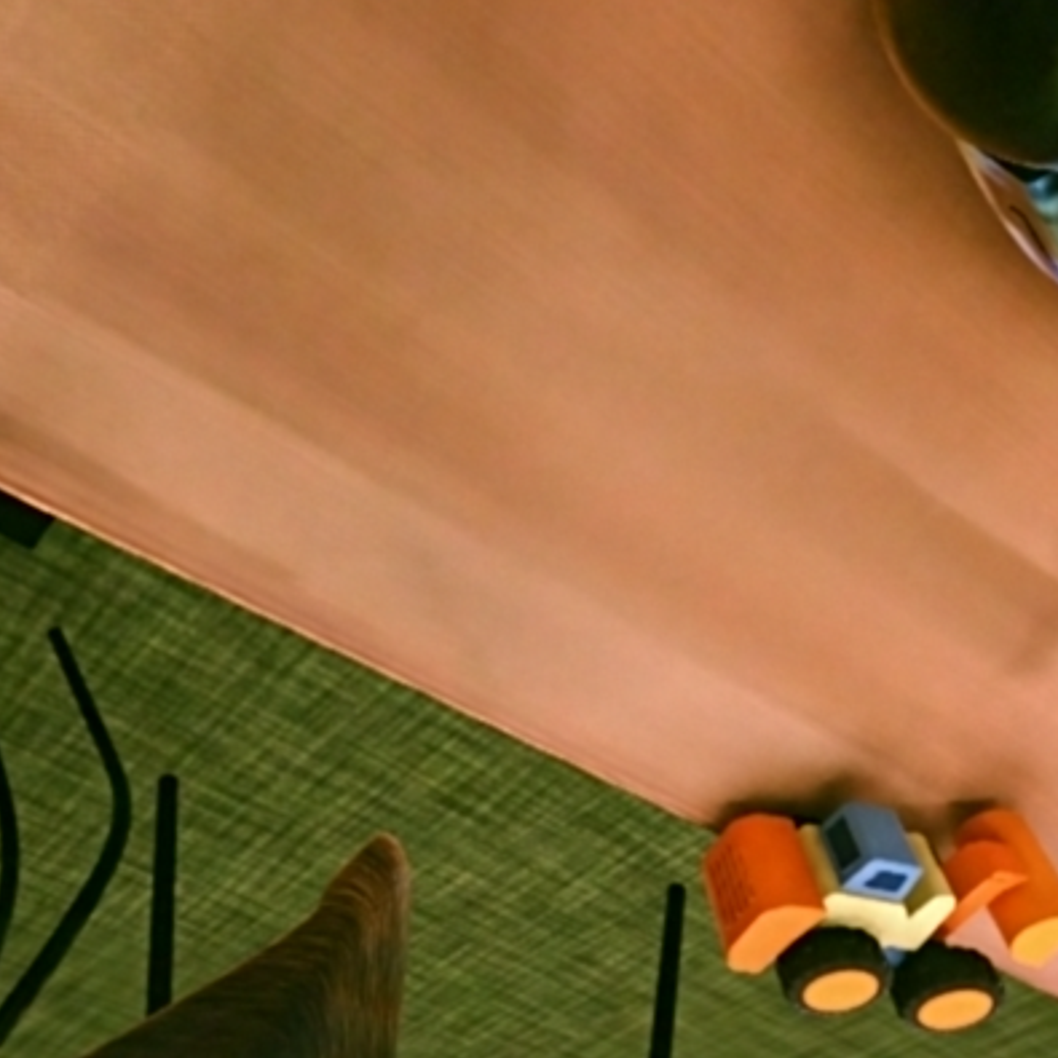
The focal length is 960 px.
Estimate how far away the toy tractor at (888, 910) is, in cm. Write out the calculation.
Real span ≈ 5.6 cm
Edges: (884, 993), (894, 811)
Span in pixels = sqrt((894 - 884)^2 + (993 - 811)^2) = 182 px
Distance = focal length * real span / span in pixels = 960 * 5.6 / 182 = 29.5 cm
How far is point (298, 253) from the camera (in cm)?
21.3
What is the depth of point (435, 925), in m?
1.187
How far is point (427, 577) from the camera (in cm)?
26.8
